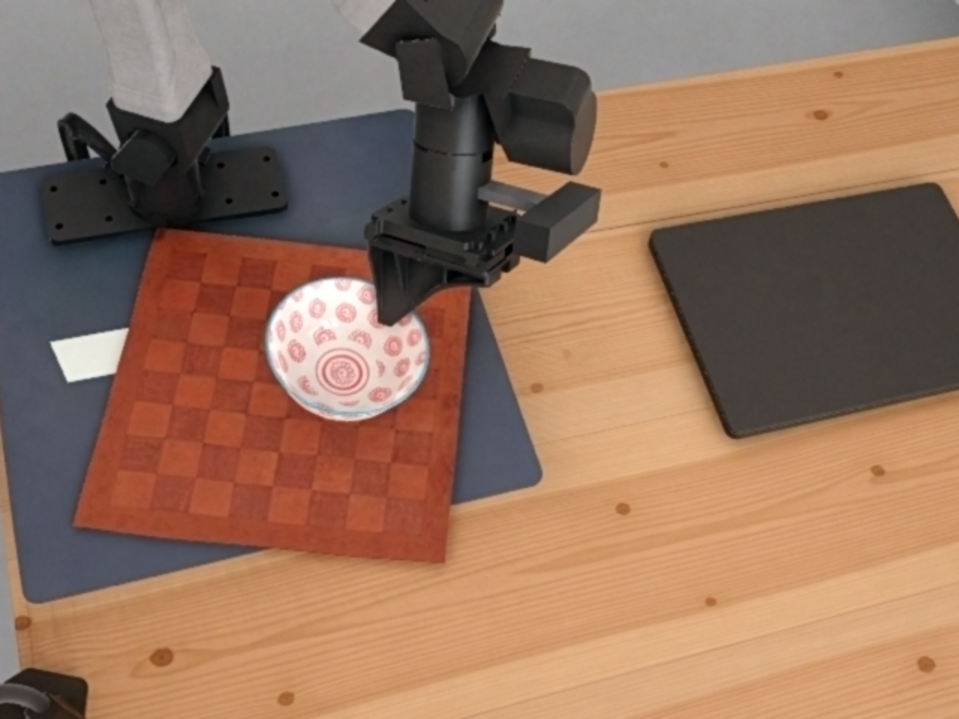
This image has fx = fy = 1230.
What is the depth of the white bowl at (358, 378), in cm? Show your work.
Physical size ≈ 11.9 cm
Edges: (278, 304), (410, 395)
Size in the image = √((410 − 278)² + (395 − 304)²) = 160 px
Distance from the camera = focal length × physical size ÷ size in the image = 1230 × 11.9 ÷ 160 = 91.5 cm
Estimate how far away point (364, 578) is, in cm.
91.9
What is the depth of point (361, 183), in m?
1.102
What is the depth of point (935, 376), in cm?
106.8
